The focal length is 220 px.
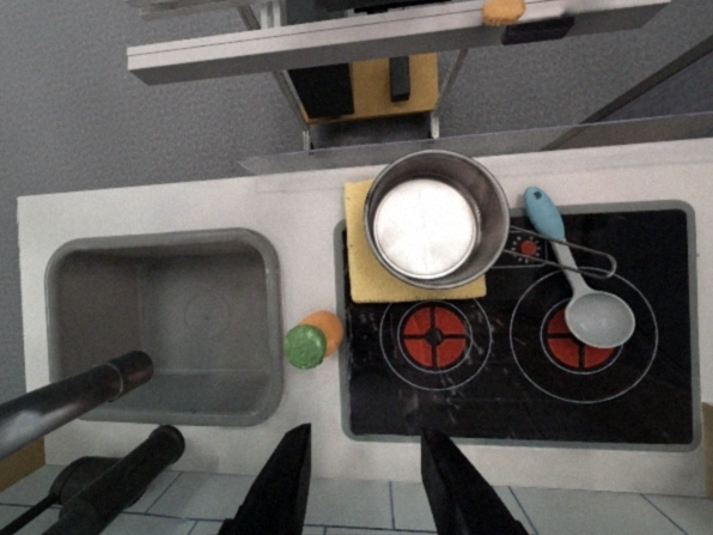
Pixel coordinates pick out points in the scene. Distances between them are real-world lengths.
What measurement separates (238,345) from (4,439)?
19.7cm

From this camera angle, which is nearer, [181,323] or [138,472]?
[138,472]

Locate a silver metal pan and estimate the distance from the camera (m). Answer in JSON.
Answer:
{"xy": [413, 230], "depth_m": 0.177}

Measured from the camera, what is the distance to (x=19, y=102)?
3.020 feet

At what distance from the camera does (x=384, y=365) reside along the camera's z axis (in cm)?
19.3

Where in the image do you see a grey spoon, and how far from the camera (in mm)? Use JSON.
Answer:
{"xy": [609, 311], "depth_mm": 172}

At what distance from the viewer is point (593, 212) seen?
0.581 feet

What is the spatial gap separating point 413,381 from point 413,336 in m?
0.038

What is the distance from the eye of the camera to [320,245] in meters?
0.198

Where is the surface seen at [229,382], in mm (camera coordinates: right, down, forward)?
(-149, 132, 255)

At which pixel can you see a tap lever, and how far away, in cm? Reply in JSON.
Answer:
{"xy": [32, 511], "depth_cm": 15.4}

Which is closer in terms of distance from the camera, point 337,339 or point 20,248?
point 337,339

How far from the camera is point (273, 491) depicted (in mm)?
75

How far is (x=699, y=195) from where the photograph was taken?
0.576 ft

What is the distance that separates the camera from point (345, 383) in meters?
0.195

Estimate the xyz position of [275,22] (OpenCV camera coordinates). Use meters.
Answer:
(-0.081, -0.242, 0.211)

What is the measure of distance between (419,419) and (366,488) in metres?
0.075

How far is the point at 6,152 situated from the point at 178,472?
5.612 feet

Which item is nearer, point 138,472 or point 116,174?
point 138,472

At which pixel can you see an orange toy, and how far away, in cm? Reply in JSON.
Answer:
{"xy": [321, 326], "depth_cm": 17.1}

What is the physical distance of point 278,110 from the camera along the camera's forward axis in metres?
0.841
